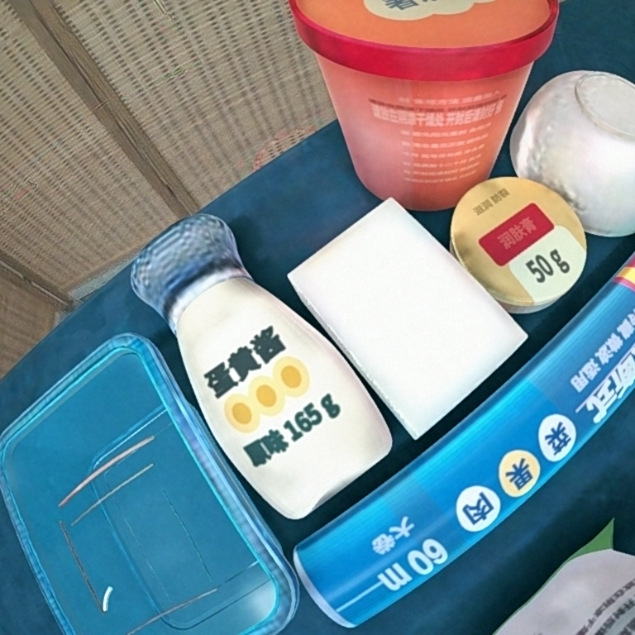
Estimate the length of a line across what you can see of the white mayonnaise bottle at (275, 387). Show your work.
True size ≈ 6.3 cm
Opposite edges: (214, 434), (333, 345)
Size in the image = √((333 − 214)² + (434 − 345)²) = 149 px
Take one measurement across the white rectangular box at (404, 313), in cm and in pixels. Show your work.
True size ≈ 6.6 cm
Opposite edges: (349, 359), (462, 266)
Size in the image = √((462 − 349)² + (359 − 266)²) = 146 px
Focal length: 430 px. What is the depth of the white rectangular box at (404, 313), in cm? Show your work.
Depth = focal length × true size / size in the image = 430 × 6.6 / 146 = 19.4 cm
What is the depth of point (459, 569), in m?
0.173
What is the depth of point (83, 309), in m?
0.255
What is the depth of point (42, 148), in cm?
70.7
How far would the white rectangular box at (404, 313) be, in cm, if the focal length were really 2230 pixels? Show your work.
Depth = focal length × true size / size in the image = 2230 × 6.6 / 146 = 100.8 cm
